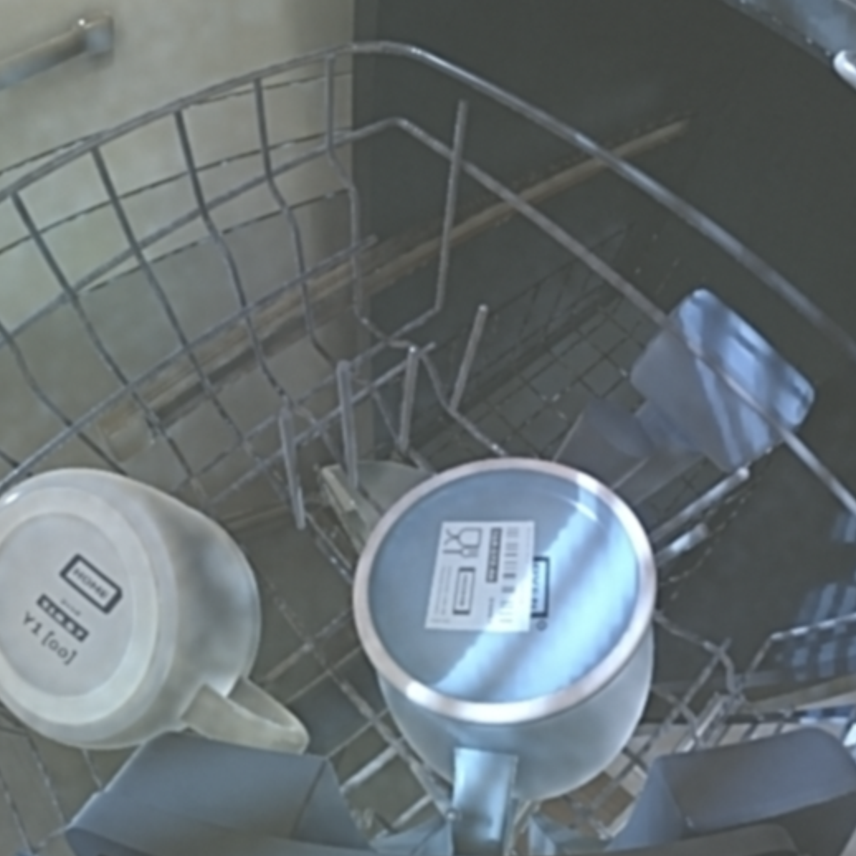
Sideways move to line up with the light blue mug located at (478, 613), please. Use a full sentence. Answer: To line the gripper up with the light blue mug located at (478, 613), it needs to move 0.4 cm left.
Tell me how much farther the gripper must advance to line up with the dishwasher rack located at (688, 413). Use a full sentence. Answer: To be level with the dishwasher rack located at (688, 413), the gripper must still advance 10.3 cm.
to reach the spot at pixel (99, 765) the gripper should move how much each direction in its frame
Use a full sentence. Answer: To land the fingertips on the spot at pixel (99, 765), translate the gripper 27.3 cm left, 15.3 cm down and 11.3 cm forward.
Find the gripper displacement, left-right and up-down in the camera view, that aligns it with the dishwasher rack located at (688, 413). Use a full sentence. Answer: The in-plane displacement between the gripper axis and the dishwasher rack located at (688, 413) amounts to 7.9 cm right and 10.2 cm up.
